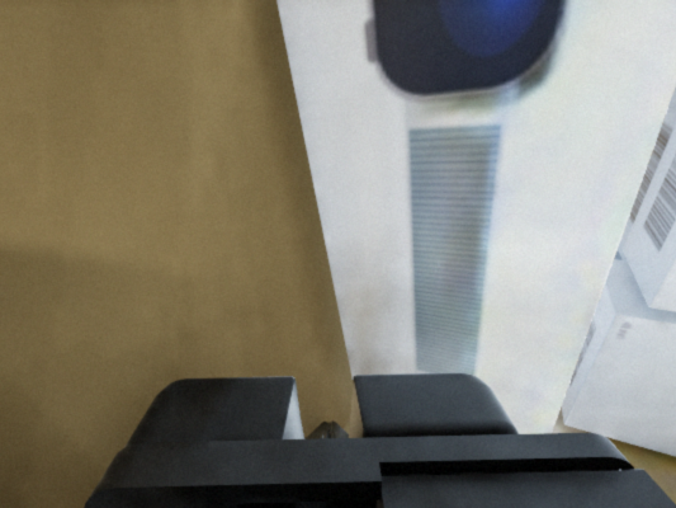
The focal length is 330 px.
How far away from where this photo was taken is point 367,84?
0.252 ft

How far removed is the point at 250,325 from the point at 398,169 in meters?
0.06

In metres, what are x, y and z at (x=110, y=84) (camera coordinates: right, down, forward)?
(-0.035, -0.026, 0.050)

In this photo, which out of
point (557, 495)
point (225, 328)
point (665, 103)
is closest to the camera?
point (557, 495)

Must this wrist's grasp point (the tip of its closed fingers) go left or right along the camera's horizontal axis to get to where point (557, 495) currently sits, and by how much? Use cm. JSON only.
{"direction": "right", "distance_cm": 2.7}

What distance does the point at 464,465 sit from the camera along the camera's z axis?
0.04 meters

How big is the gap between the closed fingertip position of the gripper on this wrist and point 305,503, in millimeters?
121

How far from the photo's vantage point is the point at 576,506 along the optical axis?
33 mm

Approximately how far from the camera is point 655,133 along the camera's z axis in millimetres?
62

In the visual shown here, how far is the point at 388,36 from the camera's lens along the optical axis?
2.75 inches

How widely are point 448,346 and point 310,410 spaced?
0.06 metres

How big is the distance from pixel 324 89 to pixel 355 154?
18 mm

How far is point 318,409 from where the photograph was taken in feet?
0.47

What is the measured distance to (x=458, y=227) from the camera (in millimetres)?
88

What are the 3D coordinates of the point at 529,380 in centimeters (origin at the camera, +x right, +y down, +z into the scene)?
(6.1, 4.1, 10.7)

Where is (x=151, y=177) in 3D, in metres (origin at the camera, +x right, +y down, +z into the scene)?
(-0.033, -0.014, 0.058)

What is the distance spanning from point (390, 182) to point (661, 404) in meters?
0.15

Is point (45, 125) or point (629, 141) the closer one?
point (45, 125)

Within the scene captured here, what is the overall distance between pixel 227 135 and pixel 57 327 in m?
0.05

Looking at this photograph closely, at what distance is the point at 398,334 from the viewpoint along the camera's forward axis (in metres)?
0.12

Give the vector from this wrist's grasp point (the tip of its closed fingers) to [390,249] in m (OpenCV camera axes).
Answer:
(0.020, -0.080, -0.047)

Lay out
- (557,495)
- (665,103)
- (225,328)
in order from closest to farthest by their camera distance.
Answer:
(557,495) < (665,103) < (225,328)

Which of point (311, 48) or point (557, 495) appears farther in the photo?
point (311, 48)

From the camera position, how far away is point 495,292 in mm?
94

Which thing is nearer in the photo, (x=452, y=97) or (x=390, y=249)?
(x=452, y=97)

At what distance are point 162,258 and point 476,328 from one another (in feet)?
0.30
